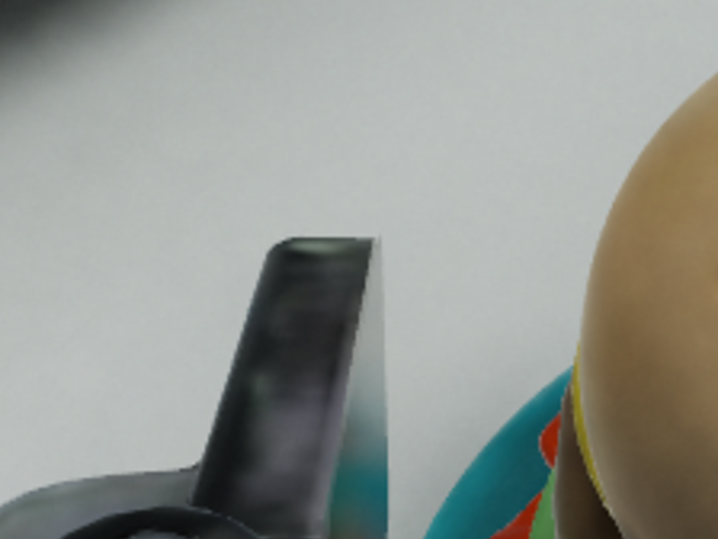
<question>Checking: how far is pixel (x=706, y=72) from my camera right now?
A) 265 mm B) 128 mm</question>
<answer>A</answer>
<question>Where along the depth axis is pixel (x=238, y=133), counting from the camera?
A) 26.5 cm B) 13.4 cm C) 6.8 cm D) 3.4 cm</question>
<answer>A</answer>
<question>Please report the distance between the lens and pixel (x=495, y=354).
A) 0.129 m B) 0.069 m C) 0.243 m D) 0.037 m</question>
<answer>C</answer>
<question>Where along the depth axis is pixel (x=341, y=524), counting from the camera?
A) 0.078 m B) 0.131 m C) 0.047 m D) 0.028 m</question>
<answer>B</answer>
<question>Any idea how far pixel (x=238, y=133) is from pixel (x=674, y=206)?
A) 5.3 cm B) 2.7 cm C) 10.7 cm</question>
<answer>C</answer>
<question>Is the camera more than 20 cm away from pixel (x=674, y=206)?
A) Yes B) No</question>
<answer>B</answer>
